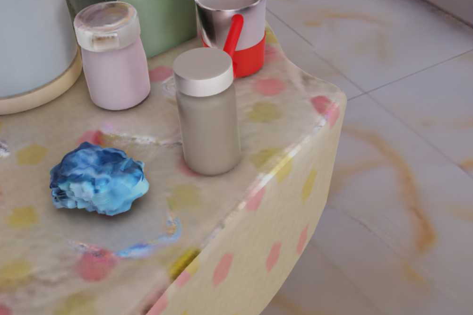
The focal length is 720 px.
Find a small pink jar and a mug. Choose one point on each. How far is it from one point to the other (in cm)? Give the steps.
Small pink jar: pixel (122, 77), depth: about 69.7 cm
Mug: pixel (236, 15), depth: about 69.5 cm
Offset in the image plane: about 12.6 cm
Depth offset = 69.7 - 69.5 = 0.2 cm
Distance = sqrt(offset in the image plane^2 + depth offset^2) = sqrt(12.6^2 + 0.2^2) = 12.6 cm
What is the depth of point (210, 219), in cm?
59.2
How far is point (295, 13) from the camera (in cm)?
237.3
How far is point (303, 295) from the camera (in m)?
1.467
